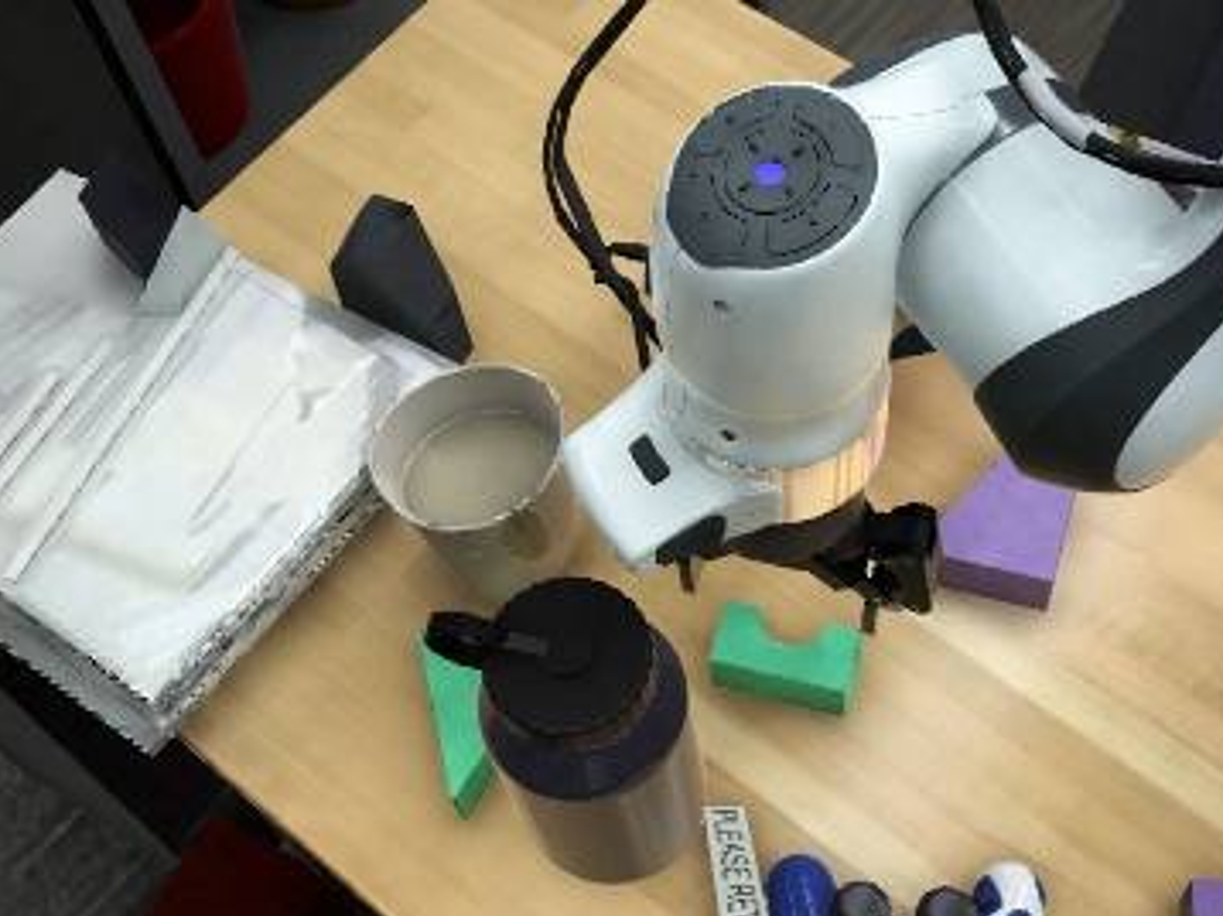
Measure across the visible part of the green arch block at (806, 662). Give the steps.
Physical size ≈ 7.7 cm
Endpoints: (714, 639), (856, 675)
Apparent size = sqrt((856 - 714)^2 + (675 - 639)^2) = 146 px
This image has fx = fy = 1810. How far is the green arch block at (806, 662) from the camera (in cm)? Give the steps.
Depth = focal length * physical size / apparent size = 1810 * 7.7 / 146 = 95.5 cm
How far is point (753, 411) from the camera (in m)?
0.649
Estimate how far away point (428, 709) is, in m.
0.995
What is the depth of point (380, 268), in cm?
100.6
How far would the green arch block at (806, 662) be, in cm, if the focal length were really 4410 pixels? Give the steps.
Depth = focal length * physical size / apparent size = 4410 * 7.7 / 146 = 232.6 cm
